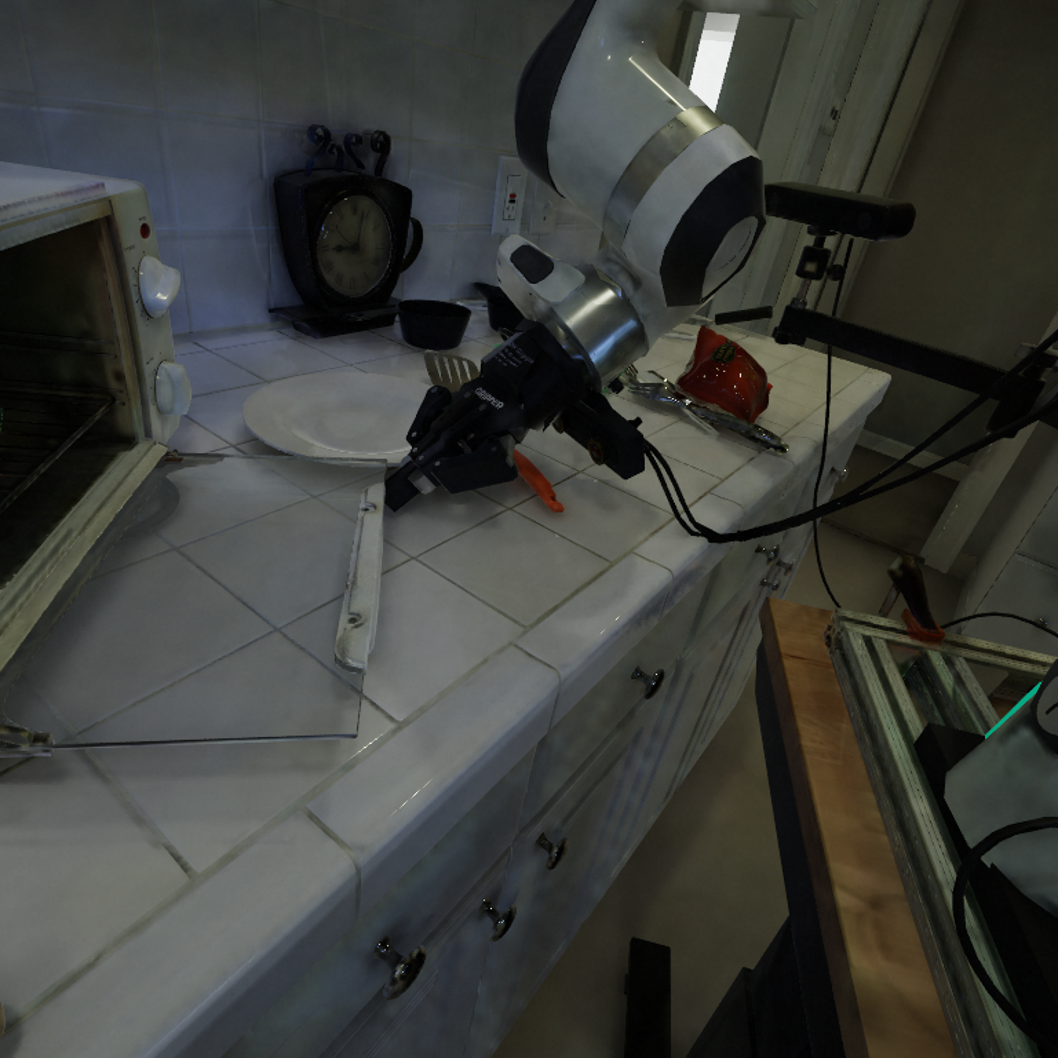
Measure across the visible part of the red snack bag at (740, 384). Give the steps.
True span ≈ 11.2 cm
Edge pixels: (690, 359), (768, 398)
Span in the image = √((768 - 690)² + (398 - 359)²) = 87 px
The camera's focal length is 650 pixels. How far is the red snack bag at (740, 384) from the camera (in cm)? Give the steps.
Depth = focal length · true span / span in the image = 650 · 11.2 / 87 = 83.7 cm
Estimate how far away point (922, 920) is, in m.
0.417
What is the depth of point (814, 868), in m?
0.468
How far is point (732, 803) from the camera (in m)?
1.437
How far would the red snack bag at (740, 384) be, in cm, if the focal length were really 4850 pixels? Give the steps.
Depth = focal length · true span / span in the image = 4850 · 11.2 / 87 = 624.4 cm
